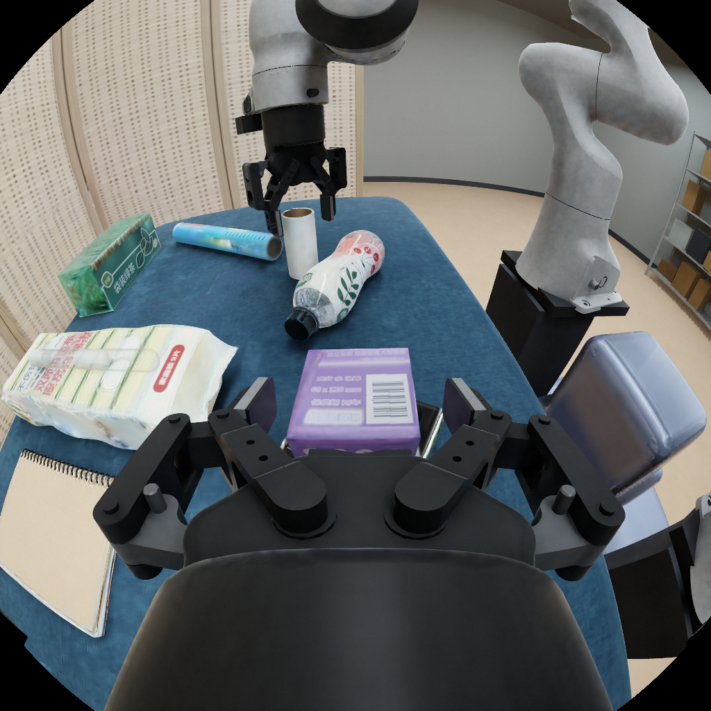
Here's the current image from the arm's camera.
Depth comparison of the plastic bottle at <341, 275> and the blue cling film roll at <218, 235>: the farther is the blue cling film roll.
Looking through the camera, the spot at <646, 421> is about 23 centimetres away.
The z-distance from the camera to the spot at <80, 210> is 62 centimetres.
